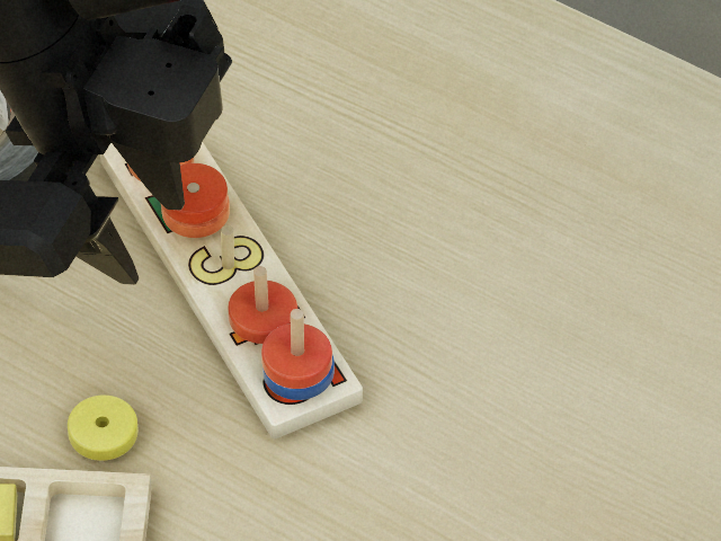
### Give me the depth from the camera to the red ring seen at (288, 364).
Approximately 167 cm

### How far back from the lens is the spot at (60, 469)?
Approximately 167 cm

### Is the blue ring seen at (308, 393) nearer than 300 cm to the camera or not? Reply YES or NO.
YES

